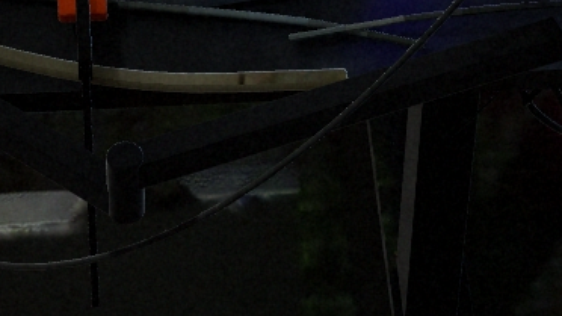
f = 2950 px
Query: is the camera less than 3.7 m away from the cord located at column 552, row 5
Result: Yes.
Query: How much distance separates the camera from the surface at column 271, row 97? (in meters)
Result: The camera is separated from the surface at column 271, row 97 by 2.17 m.
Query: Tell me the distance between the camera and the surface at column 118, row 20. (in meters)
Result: The surface at column 118, row 20 has a depth from the camera of 2.20 m.
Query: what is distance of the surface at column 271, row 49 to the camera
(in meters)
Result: From the look of it, the surface at column 271, row 49 is 2.18 m from the camera.
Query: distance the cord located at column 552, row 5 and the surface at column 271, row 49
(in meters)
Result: The direct distance between the cord located at column 552, row 5 and the surface at column 271, row 49 works out to 0.21 m.
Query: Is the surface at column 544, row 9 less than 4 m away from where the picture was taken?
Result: Yes.
